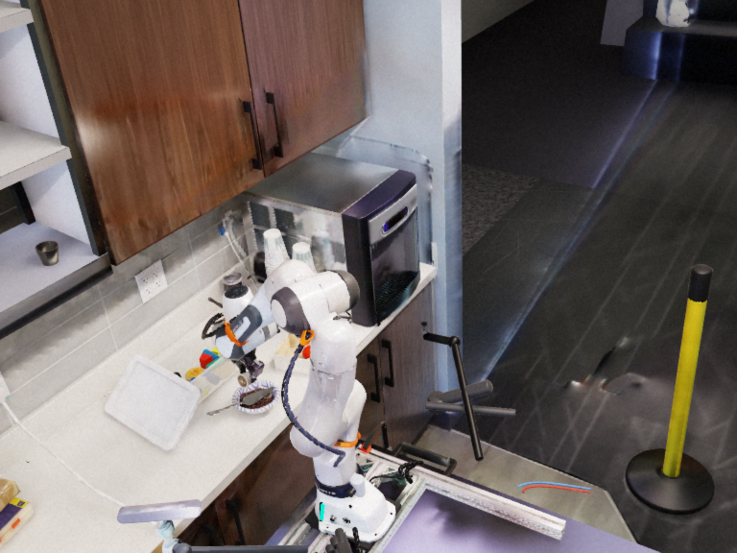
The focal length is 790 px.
I'd like the distance from the camera to point [66, 74].
Roughly 180 centimeters.

Depth reading at the stanchion at pixel [646, 472]?
Roughly 319 centimeters.

Estimate depth: the white power cable at pixel [69, 468].
Roughly 216 centimeters.

i need the depth for the tote lid at pixel [143, 394]
Roughly 245 centimeters.

